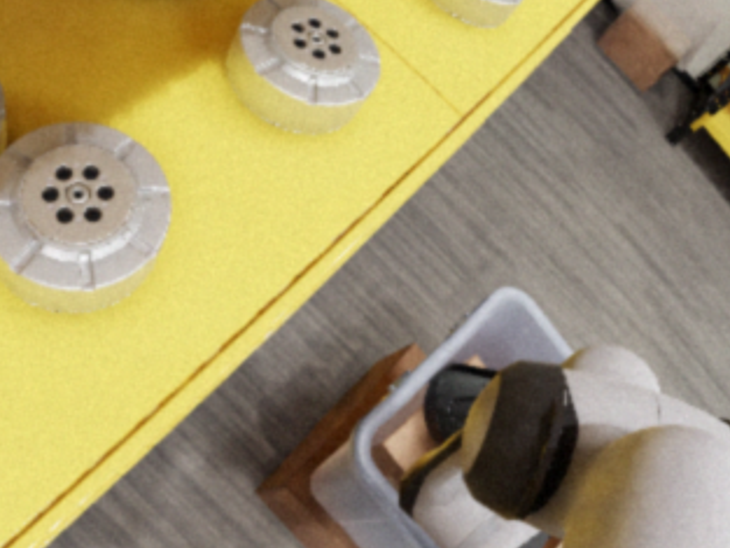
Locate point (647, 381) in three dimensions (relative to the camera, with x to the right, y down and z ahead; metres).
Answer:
(0.217, 0.079, 0.494)

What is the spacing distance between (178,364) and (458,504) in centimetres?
51.4

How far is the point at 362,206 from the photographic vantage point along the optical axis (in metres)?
0.418

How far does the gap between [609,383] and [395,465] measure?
0.660 m

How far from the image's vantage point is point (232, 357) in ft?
1.130

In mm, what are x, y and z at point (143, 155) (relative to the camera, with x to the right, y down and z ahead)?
(-110, -60, 329)

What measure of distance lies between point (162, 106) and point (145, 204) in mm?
94

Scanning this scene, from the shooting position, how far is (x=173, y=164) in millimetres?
373

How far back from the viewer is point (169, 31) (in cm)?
41.0

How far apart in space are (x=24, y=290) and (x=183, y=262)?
87mm

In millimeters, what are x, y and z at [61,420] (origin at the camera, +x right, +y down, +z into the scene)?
(-140, 70, 294)

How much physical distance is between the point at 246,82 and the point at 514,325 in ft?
2.939

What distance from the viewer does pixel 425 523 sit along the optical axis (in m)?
0.770

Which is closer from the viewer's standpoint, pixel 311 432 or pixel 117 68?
pixel 117 68

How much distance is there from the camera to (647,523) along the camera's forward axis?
0.280 meters

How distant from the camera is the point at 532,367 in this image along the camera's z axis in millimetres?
421

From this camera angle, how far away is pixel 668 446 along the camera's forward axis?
0.307 meters

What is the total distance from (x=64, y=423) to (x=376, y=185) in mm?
235

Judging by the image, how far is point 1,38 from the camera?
1.169 feet
